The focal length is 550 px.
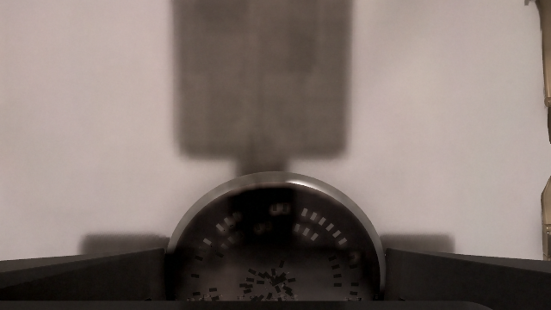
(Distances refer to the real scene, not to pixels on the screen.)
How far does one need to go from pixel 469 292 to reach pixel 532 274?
18mm

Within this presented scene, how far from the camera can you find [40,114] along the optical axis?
14.5 centimetres

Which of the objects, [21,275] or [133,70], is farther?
[133,70]

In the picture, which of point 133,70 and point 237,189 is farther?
point 133,70

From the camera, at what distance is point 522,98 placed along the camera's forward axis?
0.143 metres

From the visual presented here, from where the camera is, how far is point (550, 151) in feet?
0.481

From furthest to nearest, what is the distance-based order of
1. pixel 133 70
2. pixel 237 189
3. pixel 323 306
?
pixel 133 70 → pixel 237 189 → pixel 323 306

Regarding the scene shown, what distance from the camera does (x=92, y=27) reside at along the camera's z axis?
0.459ft

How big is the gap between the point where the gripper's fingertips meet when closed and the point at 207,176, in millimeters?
35

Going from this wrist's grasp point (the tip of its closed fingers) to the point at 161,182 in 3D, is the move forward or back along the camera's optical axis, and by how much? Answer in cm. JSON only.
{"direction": "forward", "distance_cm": 2.0}

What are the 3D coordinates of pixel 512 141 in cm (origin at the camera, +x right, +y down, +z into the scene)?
(6.3, -0.4, 14.6)

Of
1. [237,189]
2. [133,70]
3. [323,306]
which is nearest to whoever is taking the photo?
[323,306]

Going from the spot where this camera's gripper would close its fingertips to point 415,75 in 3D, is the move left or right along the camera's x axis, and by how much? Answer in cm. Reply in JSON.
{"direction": "right", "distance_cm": 3.6}

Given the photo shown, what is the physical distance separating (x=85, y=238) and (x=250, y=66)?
2.63 inches

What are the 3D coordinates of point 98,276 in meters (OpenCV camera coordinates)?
(-0.027, 0.019, 0.084)

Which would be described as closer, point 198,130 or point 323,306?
point 323,306

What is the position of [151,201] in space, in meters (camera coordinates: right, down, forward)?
(-0.034, 0.013, 0.151)

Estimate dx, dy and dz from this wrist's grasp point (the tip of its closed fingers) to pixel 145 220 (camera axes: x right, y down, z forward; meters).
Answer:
(-0.036, -0.010, 0.022)

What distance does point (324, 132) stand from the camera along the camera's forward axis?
0.479 ft

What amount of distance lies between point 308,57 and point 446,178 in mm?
50

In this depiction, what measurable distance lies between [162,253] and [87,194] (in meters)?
0.038

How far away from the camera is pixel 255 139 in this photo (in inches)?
5.77

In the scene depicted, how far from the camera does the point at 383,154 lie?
14.7 cm

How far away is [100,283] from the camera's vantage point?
0.085m

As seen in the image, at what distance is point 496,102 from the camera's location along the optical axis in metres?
0.144

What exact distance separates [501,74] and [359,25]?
0.129ft
